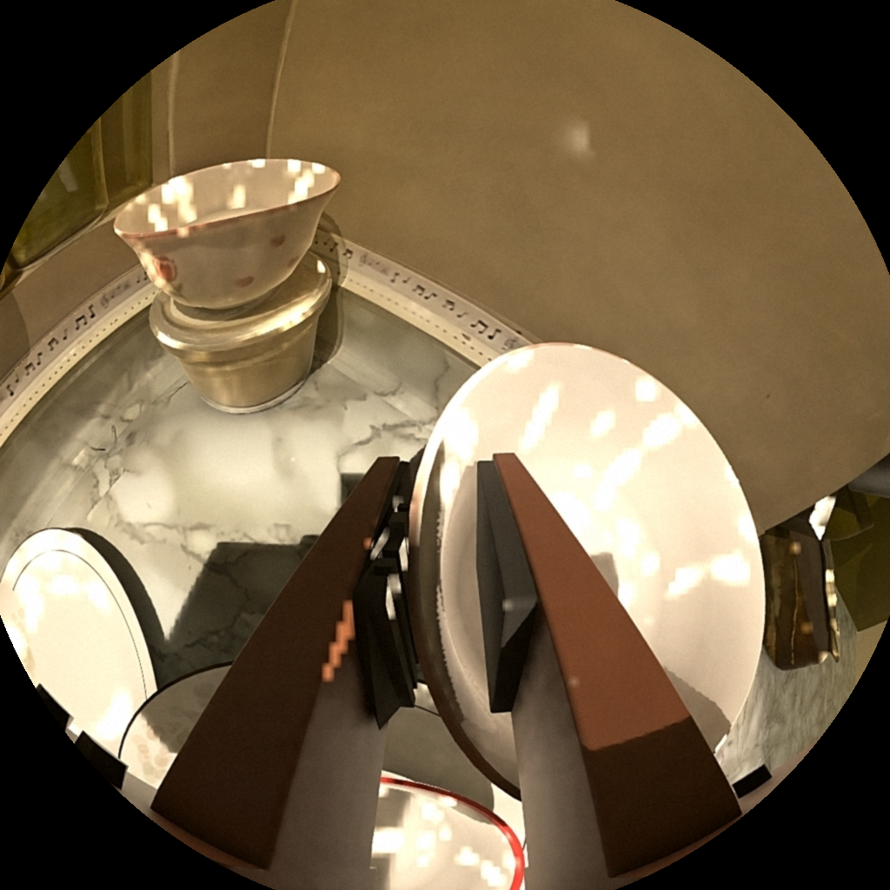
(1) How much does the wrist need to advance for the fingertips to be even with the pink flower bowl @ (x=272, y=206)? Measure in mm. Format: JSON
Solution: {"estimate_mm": 119}
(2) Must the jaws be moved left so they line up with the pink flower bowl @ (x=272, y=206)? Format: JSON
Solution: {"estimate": true}
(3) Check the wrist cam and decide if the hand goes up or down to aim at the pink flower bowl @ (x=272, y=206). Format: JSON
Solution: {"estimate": "up"}
